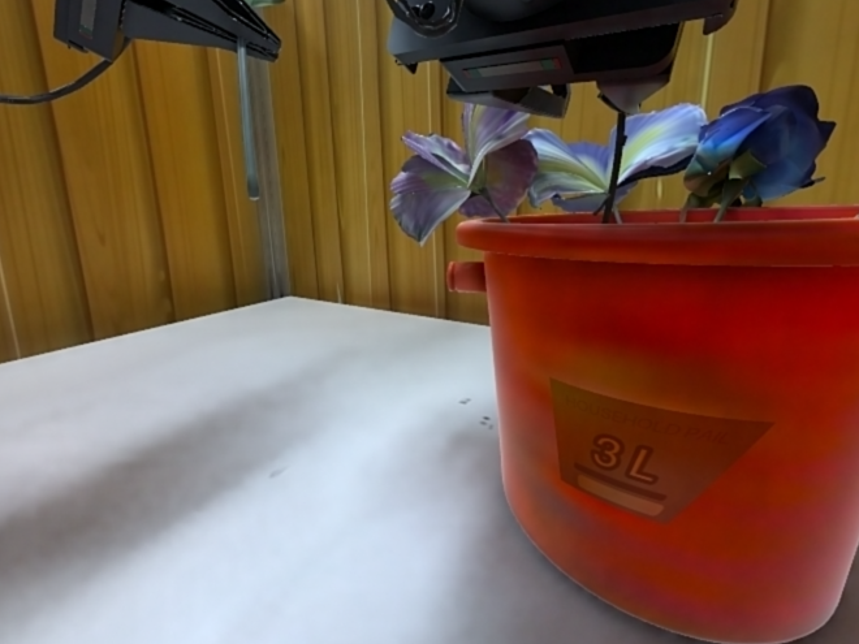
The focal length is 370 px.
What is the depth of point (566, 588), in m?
0.161
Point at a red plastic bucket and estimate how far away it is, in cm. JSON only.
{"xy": [739, 456], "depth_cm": 11.7}
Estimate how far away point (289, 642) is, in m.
0.145
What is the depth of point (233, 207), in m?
0.753
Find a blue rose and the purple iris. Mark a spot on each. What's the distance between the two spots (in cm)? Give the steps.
Blue rose: at (729, 151), depth ≈ 21.6 cm
Purple iris: at (499, 132), depth ≈ 19.8 cm
Difference in the image plane ≈ 13.9 cm
Depth difference = 21.6 - 19.8 = 1.8 cm
Total distance = sqrt(difference in the image plane^2 + depth difference^2) = sqrt(13.9^2 + 1.8^2) = 14.0 cm
